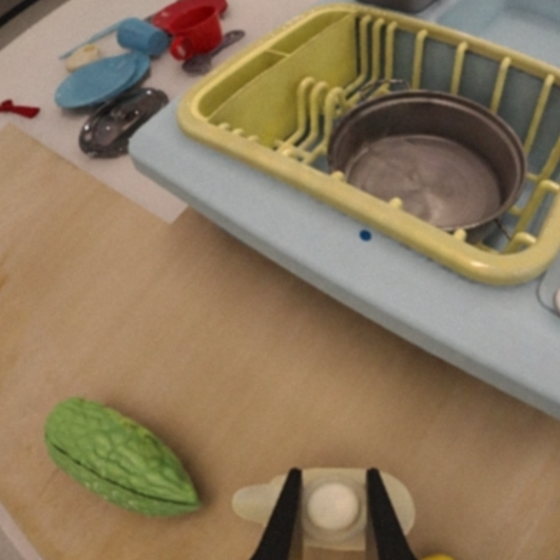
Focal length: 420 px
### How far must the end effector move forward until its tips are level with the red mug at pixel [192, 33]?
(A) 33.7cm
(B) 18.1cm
A

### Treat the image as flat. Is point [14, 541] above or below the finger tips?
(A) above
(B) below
B

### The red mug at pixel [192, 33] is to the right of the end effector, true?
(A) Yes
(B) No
B

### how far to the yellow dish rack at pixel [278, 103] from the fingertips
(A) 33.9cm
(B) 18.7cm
B

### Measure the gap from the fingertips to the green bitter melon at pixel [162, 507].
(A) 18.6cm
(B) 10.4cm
B

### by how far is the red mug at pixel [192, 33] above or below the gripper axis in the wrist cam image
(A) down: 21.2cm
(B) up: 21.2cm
B

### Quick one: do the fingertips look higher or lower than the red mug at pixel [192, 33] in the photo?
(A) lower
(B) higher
A

